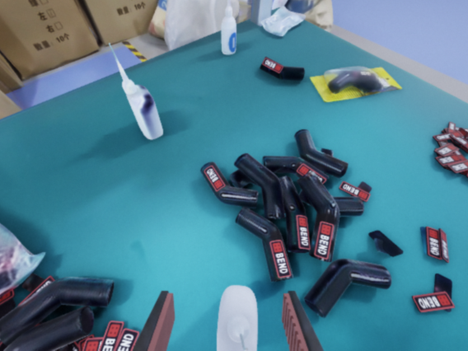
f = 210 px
how far to the point at <196, 300> from gripper tips in each direction
1) right: 3 centimeters / up: 7 centimeters / forward: 6 centimeters
2) left: 3 centimeters / down: 7 centimeters / forward: 6 centimeters
3) right: 3 centimeters / down: 7 centimeters / forward: 6 centimeters
4) left: 3 centimeters / up: 7 centimeters / forward: 6 centimeters
2
Teleop here — fingers closer to the label at <365, 196> or the point at <425, 136>?
1) the point at <425, 136>
2) the label at <365, 196>
2
According to the camera on the gripper, do we move up or down to point at the point at <383, 308>?
1) up
2) down
2
What's the approach-axis offset to the point at <383, 308> from the fingertips?
1) 3 centimeters
2) 6 centimeters
3) 1 centimeter
4) 2 centimeters
2
Does the point at <383, 308> appear on the right-hand side relative to the gripper?
1) Yes
2) No
1
